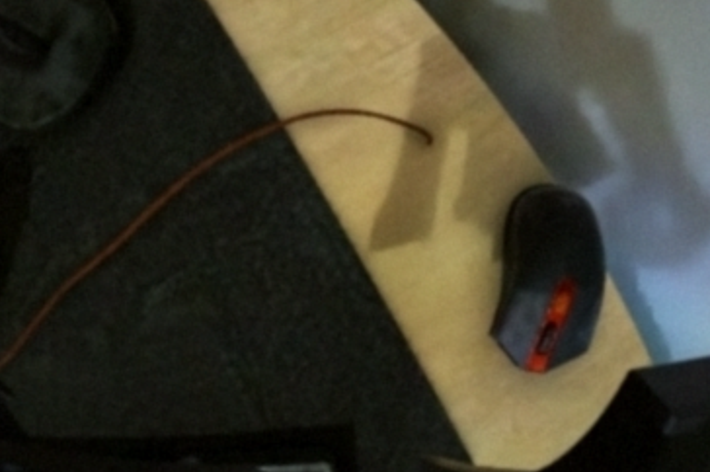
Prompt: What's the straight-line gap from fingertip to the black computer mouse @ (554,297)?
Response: I estimate 0.169 m.

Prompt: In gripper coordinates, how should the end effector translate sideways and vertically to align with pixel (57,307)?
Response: It's 0.176 m left and 0.031 m down in the gripper's frame.

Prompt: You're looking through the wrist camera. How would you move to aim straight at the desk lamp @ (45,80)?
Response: Approximately 0.189 m left and 0.122 m up.

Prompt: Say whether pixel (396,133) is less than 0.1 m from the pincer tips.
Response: No.

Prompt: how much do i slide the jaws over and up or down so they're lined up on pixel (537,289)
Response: Go 0.126 m right and 0.014 m up.

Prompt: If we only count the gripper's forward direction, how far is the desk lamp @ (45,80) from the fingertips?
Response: Around 0.214 m forward.

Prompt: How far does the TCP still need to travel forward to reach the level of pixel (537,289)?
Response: 0.102 m.

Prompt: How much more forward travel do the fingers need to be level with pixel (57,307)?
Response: 0.157 m in the pointing direction.

